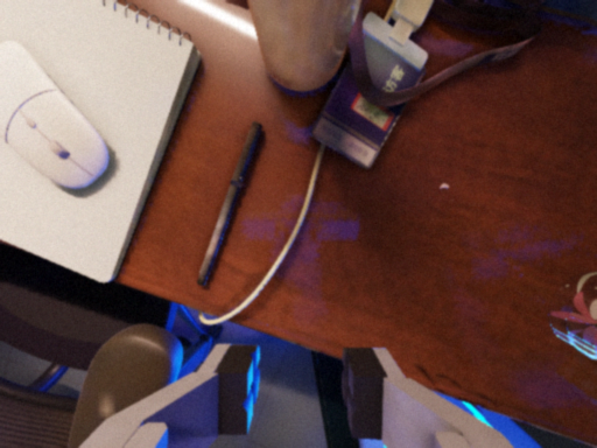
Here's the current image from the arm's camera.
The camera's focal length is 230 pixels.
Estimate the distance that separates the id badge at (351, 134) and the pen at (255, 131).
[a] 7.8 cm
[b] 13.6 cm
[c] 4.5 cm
a
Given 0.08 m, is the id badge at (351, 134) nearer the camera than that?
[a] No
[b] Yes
a
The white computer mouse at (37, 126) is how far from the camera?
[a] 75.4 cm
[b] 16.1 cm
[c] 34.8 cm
b
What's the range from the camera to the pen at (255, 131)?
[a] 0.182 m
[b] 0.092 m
a
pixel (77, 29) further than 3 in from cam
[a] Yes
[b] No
a
